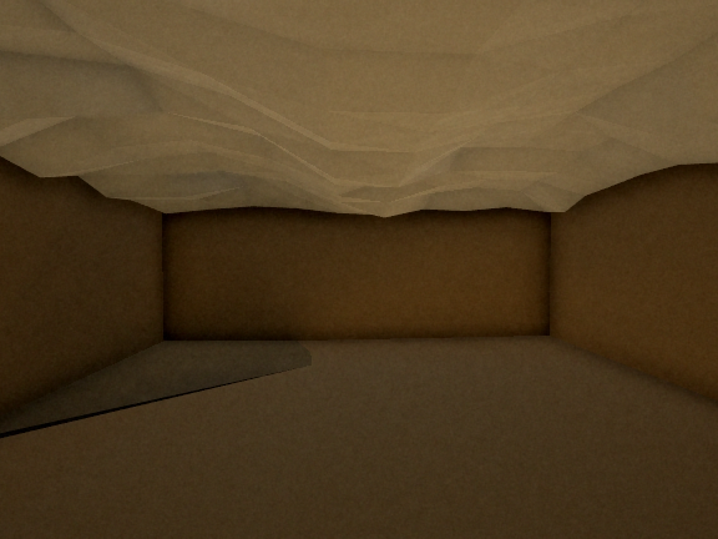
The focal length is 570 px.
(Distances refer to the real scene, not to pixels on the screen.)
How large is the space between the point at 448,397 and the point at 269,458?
0.07 metres

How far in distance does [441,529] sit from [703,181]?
0.485 feet

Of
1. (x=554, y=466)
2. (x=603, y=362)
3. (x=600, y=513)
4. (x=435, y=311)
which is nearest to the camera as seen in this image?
(x=600, y=513)

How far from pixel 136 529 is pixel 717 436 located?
0.14m

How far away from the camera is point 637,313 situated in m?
0.22

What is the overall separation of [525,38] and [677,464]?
0.10 metres

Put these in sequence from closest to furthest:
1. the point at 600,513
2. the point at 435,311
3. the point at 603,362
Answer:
the point at 600,513
the point at 603,362
the point at 435,311

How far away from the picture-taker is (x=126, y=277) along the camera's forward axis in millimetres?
265

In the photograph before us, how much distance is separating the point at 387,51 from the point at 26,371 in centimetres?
16.0

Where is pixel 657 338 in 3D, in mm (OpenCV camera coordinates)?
(112, 26, 207)

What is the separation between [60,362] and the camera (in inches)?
8.04

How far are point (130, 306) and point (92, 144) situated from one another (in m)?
0.11

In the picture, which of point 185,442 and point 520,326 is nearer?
point 185,442

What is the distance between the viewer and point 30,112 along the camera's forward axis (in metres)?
0.13

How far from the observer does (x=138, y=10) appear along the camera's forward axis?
0.294 feet

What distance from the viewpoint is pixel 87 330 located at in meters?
0.23

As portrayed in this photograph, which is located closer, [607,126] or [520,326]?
[607,126]

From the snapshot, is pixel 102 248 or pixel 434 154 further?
pixel 102 248

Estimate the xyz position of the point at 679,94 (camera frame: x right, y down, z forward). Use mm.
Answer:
(74, -40, 126)

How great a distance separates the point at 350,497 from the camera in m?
0.11

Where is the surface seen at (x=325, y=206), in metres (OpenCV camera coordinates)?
(-0.017, -0.033, 0.298)

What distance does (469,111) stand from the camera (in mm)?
118

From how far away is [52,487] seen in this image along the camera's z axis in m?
0.12
